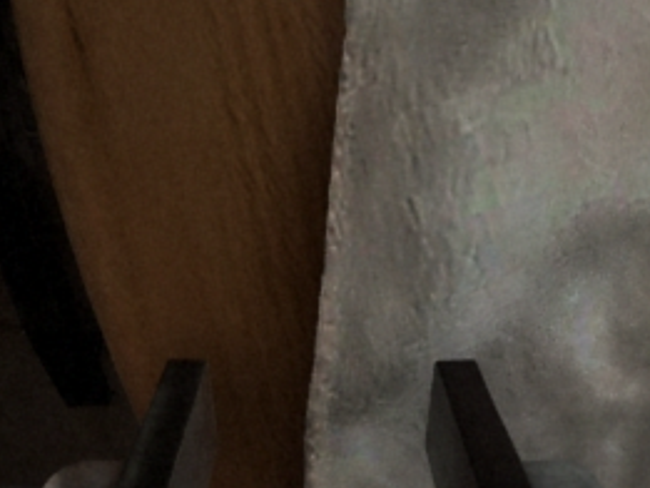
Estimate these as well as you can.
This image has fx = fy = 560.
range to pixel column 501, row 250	9.5 cm
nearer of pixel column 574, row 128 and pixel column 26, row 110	Pixel column 574, row 128
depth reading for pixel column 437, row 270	9.4 cm
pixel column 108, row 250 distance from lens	11.2 cm
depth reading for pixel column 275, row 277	11.4 cm
